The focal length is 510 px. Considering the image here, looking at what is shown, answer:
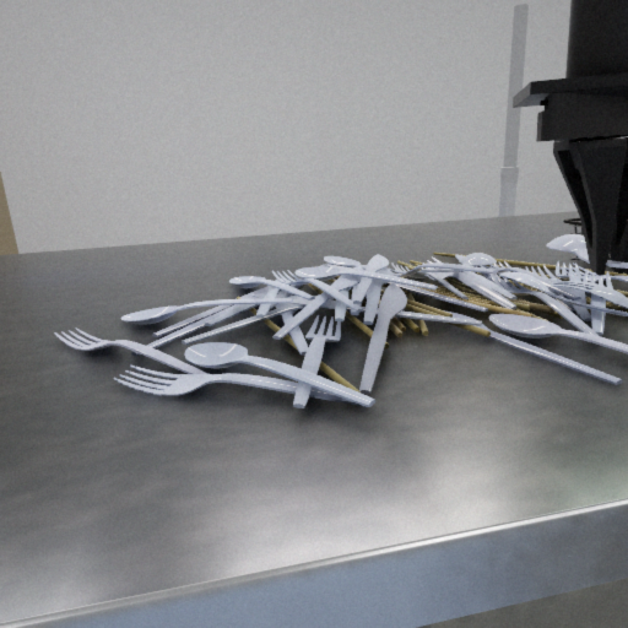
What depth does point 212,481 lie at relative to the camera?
0.719ft

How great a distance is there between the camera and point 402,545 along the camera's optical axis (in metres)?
0.180

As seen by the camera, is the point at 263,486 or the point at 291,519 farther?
the point at 263,486

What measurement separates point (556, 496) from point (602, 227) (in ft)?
0.481

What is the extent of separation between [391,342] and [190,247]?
0.520m

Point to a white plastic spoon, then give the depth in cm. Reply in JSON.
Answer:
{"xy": [540, 329], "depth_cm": 36.9}

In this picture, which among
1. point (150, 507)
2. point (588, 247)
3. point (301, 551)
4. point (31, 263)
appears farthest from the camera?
point (31, 263)

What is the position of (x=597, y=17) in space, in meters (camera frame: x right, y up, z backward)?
(0.136, 0.142, -0.241)

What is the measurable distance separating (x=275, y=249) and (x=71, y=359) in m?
0.424

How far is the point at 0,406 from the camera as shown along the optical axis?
0.297 m

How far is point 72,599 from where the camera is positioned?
0.535 ft

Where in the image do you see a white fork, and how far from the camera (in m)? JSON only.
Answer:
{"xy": [191, 383], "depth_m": 0.307}

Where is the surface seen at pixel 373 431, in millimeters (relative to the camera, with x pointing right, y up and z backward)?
(30, -59, -253)

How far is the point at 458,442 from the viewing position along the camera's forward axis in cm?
24.0

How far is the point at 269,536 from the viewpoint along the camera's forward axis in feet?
0.610

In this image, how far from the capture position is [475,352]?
1.125 ft

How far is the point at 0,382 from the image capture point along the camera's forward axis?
33.1 centimetres

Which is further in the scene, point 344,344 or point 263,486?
point 344,344

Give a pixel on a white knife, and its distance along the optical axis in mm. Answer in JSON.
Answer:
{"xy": [396, 298], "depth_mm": 410}

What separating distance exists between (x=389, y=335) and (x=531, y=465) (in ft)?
0.569
